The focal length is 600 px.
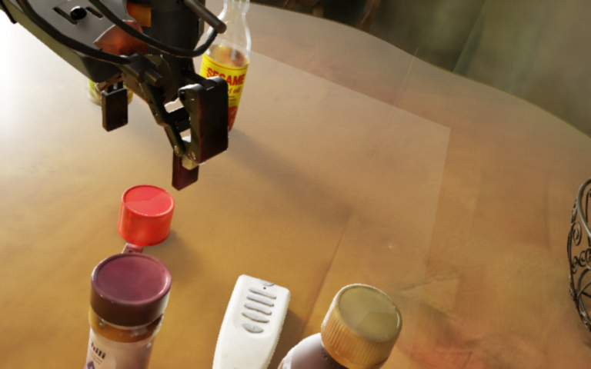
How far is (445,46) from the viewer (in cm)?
221.9

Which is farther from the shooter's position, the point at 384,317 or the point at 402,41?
the point at 402,41

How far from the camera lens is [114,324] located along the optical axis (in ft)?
1.187

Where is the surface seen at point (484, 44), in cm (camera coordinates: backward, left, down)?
(-217.3, -68.6, -50.7)

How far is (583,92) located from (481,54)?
449 mm

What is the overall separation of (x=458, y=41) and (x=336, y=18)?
0.553 meters

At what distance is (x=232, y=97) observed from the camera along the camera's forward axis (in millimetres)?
724

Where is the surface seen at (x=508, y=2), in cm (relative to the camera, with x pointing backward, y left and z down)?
(-207.1, -73.6, -63.0)

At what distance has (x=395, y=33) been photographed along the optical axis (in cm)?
208.0

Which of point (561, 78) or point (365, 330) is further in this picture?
point (561, 78)

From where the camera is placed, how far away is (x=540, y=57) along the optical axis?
1967 mm

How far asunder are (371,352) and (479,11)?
2139 mm

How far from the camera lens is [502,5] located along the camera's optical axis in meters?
2.095

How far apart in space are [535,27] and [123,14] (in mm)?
1933

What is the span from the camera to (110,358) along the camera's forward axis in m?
0.382

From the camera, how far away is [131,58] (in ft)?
0.938

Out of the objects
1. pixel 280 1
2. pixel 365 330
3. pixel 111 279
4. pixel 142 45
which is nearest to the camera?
pixel 365 330
